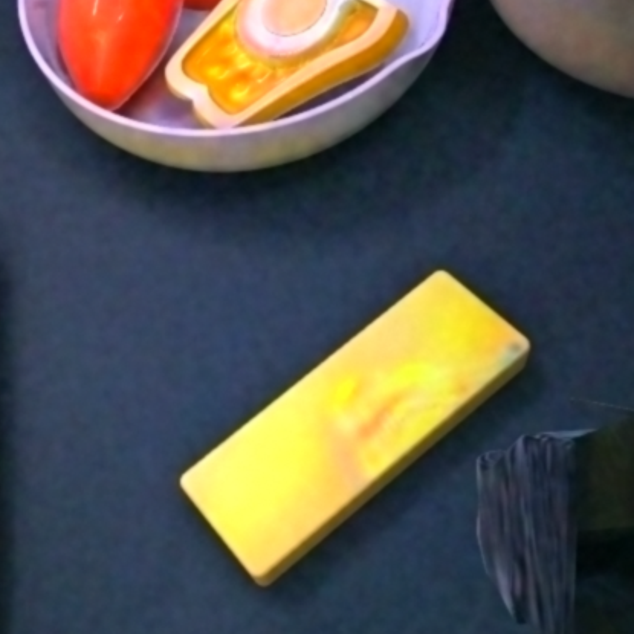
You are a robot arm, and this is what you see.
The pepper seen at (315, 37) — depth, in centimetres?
23.5 centimetres.
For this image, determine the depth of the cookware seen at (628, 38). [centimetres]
Depth: 21.2 centimetres.
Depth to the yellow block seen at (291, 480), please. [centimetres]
19.7 centimetres, roughly.
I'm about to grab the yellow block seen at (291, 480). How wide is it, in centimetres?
That'd be about 2.8 centimetres.
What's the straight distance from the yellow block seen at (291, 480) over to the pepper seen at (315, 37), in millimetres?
Around 108 millimetres.
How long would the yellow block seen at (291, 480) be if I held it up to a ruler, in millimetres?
It comes to about 76 millimetres.
